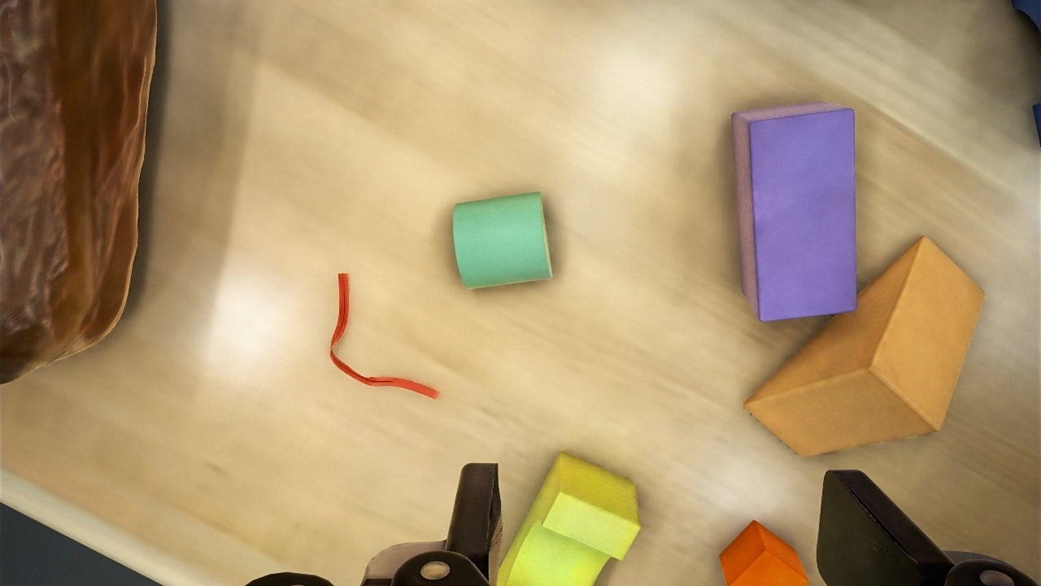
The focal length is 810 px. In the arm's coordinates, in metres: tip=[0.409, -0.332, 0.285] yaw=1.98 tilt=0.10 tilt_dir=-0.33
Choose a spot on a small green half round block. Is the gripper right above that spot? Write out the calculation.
Small green half round block: at (507, 255)
Spot straight below the gripper: (612, 265)
Offset right in the picture ≈ -0.044 m
Offset up in the picture ≈ 0.007 m
Picture right, in the arm's axes = (cos(yaw), sin(yaw)) = (cos(1.98), sin(1.98)) = (-0.398, 0.917)
Picture up, in the arm's axes = (-sin(yaw), cos(yaw)) = (-0.917, -0.398)
Move = offset right × picture right + offset up × picture up = -0.044 × (-0.398, 0.917) + 0.007 × (-0.917, -0.398) = (0.011, -0.043) m
Goal = tip + move = (0.409, -0.332) + (0.011, -0.043) = (0.420, -0.375) m
Distance to move = √(0.011² + (-0.043)²) = 0.044 m
Lined up (within 0.02 m)? 0.044 ≥ 0.02, so no
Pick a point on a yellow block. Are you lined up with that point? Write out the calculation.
Yellow block: at (577, 548)
Spot straight below the gripper: (612, 265)
Offset right in the picture ≈ -0.010 m
Offset up in the picture ≈ -0.124 m
Picture right, in the arm's axes = (cos(yaw), sin(yaw)) = (cos(1.98), sin(1.98)) = (-0.398, 0.917)
Picture up, in the arm's axes = (-sin(yaw), cos(yaw)) = (-0.917, -0.398)
Move = offset right × picture right + offset up × picture up = -0.010 × (-0.398, 0.917) + (-0.124) × (-0.917, -0.398) = (0.118, 0.040) m
Goal = tip + move = (0.409, -0.332) + (0.118, 0.040) = (0.527, -0.292) m
Distance to move = √(0.118² + 0.040²) = 0.125 m
Lined up (within 0.02 m)? 0.125 ≥ 0.02, so no
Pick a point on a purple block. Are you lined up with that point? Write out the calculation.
Purple block: at (791, 282)
Spot straight below the gripper: (612, 265)
Offset right in the picture ≈ 0.064 m
Offset up in the picture ≈ 0.005 m (as if seen from straight overhead; perspective puts the point's pixel below the landing spot)
Picture right, in the arm's axes = (cos(yaw), sin(yaw)) = (cos(1.98), sin(1.98)) = (-0.398, 0.917)
Picture up, in the arm's axes = (-sin(yaw), cos(yaw)) = (-0.917, -0.398)
Move = offset right × picture right + offset up × picture up = 0.064 × (-0.398, 0.917) + 0.005 × (-0.917, -0.398) = (-0.030, 0.057) m
Goal = tip + move = (0.409, -0.332) + (-0.030, 0.057) = (0.379, -0.275) m
Distance to move = √((-0.030)² + 0.057²) = 0.064 m
Lined up (within 0.02 m)? 0.064 ≥ 0.02, so no
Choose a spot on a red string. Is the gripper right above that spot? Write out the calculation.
Red string: at (343, 284)
Spot straight below the gripper: (612, 265)
Offset right in the picture ≈ -0.115 m
Offset up in the picture ≈ -0.012 m
Picture right, in the arm's axes = (cos(yaw), sin(yaw)) = (cos(1.98), sin(1.98)) = (-0.398, 0.917)
Picture up, in the arm's axes = (-sin(yaw), cos(yaw)) = (-0.917, -0.398)
Move = offset right × picture right + offset up × picture up = -0.115 × (-0.398, 0.917) + (-0.012) × (-0.917, -0.398) = (0.057, -0.101) m
Goal = tip + move = (0.409, -0.332) + (0.057, -0.101) = (0.466, -0.433) m
Distance to move = √(0.057² + (-0.101)²) = 0.116 m
Lined up (within 0.02 m)? 0.116 ≥ 0.02, so no
